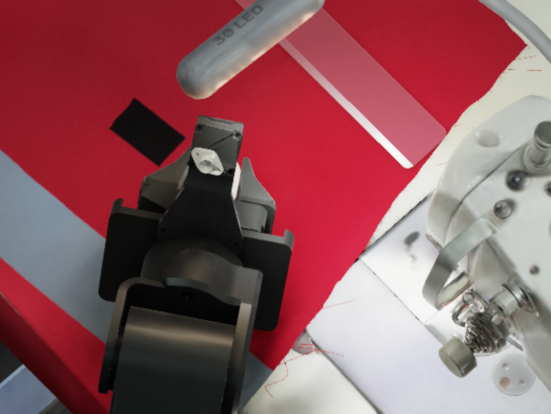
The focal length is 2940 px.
- How much distance separates the camera from the translucent pink strip at (393,104)?
- Approximately 1.76 m.
- At what distance from the camera does the metallic grey pressure screw at (539,157) appear?
- Approximately 1.50 m.
- Find the depth of the grey machine lamp at (237,38).
- Approximately 1.50 m.
- Work out how far the spot at pixel (30,66) is from the camera's viewpoint.
- Approximately 1.76 m.
- How far away from the viewer does the spot at pixel (457,97) sit?
- Approximately 1.77 m.
- What's the as-the-crow-flies distance from the metallic grey pressure screw at (539,157) to the grey machine lamp at (237,38)?
- Approximately 0.17 m.
- At what distance from the camera does the spot at pixel (409,370) appear?
- Approximately 1.71 m.
- Q: distance between the translucent pink strip at (393,104) and the spot at pixel (457,97)?
- Approximately 0.04 m.
